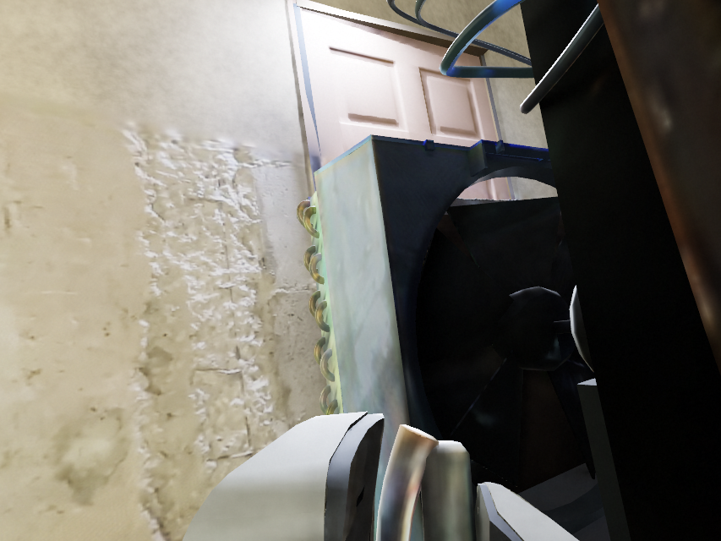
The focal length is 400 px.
the spot at (x=166, y=450) depth value (centimeters): 98.0
estimated 3D distance, the spot at (x=122, y=141) to the spot at (x=148, y=209) (centimeters): 18.8
the spot at (x=35, y=441) z distance from camera (centimeters): 89.0
camera-to-spot at (x=122, y=141) distance (centimeters): 107.5
the spot at (x=582, y=282) z-depth (centimeters): 15.0
the spot at (x=166, y=127) to the spot at (x=582, y=282) dist (centimeters): 122.0
sensor-to-spot at (x=427, y=219) distance (centimeters): 32.7
